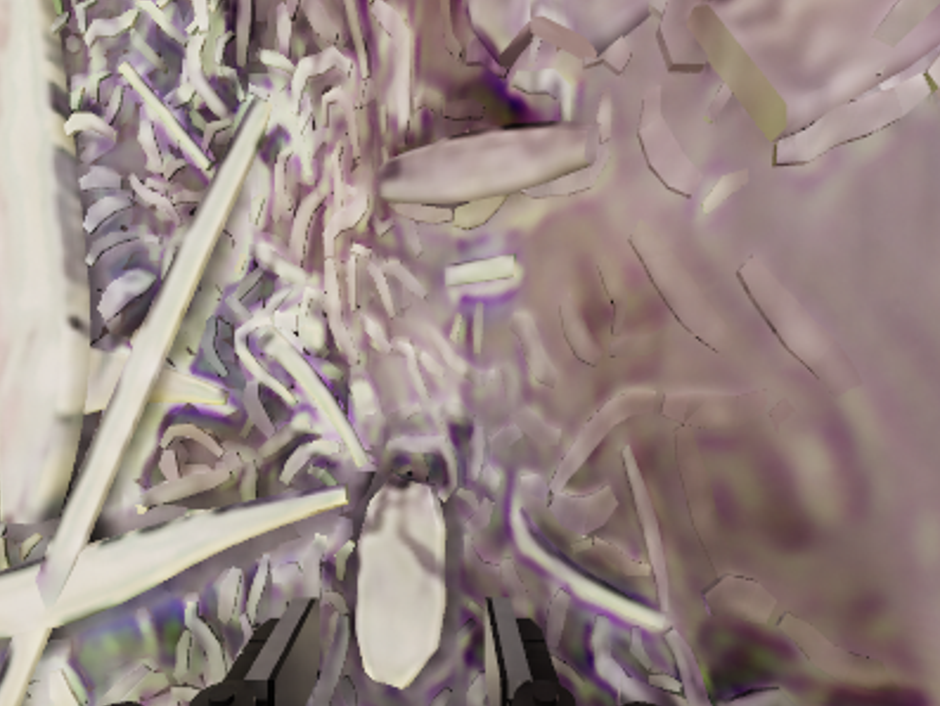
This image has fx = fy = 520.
TCP lateral offset to the pale wood chunk at (396, 629) (centimeters; use signs: + is right): -0.3
point (13, 619) left/right from fingers (centimeters; positive means right): -12.7
gripper-frame offset to the pale wood offcut at (29, 100) (centimeters; count right and down and forward as positive): (-13.3, -16.4, 3.4)
the pale wood chunk at (396, 629) along-axis distance ahead of gripper (centimeters): 2.4
